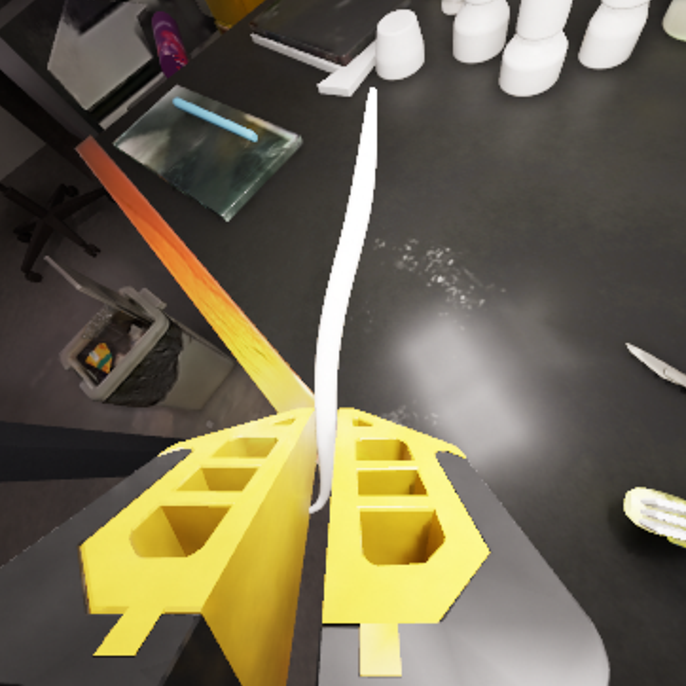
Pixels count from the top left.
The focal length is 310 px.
fingertip-to-glass slab at (201, 167) lateral offset: 12.8 cm left
the glass slab at (201, 167) height off gripper centerline, wrist view: 6.7 cm up
tool tip to the dark rectangular slab at (340, 38): 34.6 cm
end effector to the glass slab at (201, 167) axial: 24.4 cm
